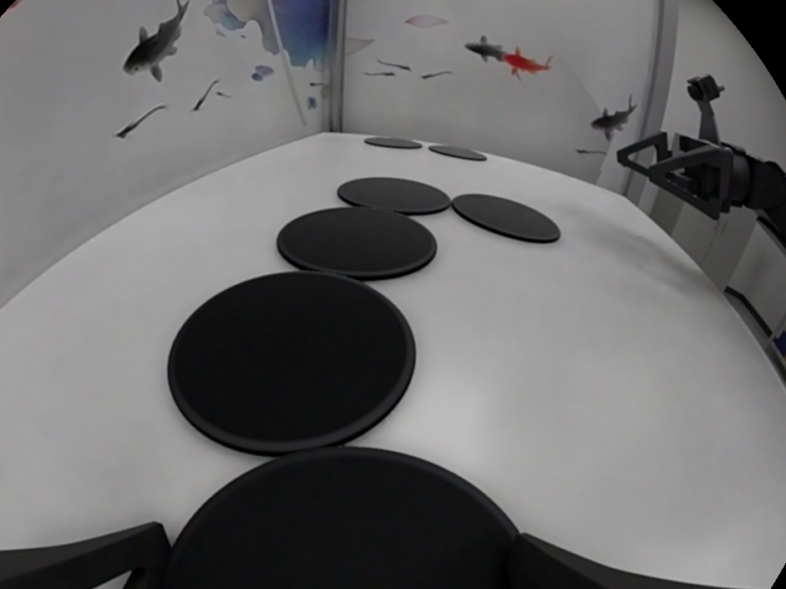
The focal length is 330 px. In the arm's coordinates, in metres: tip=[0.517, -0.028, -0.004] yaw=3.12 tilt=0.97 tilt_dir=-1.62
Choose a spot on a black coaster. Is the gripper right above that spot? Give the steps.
Black coaster: at (490, 212)
Spot straight below the gripper: (333, 564)
Gap right in the image ≈ 0.126 m
Gap up in the image ≈ 0.273 m
Image right, in the arm's axes = (cos(yaw), sin(yaw)) = (cos(3.12), sin(3.12)) = (-1.000, 0.022)
Image up, in the arm's axes = (-sin(yaw), cos(yaw)) = (-0.022, -1.000)
Move = gap right × image right + gap up × image up = 0.126 × (-1.000, 0.022) + 0.273 × (-0.022, -1.000) = (-0.132, -0.270) m
Target = tip + move = (0.517, -0.028) + (-0.132, -0.270) = (0.385, -0.298) m
Distance to move = √((-0.132)² + (-0.270)²) = 0.301 m
Lined up (within 0.02 m)? 0.301 ≥ 0.02, so no
